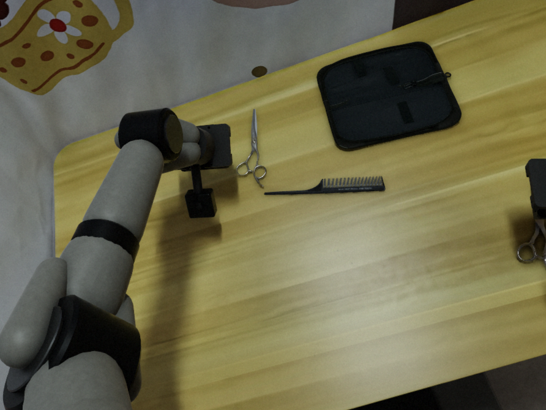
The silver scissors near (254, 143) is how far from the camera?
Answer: Around 821 mm.
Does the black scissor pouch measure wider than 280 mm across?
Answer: No.
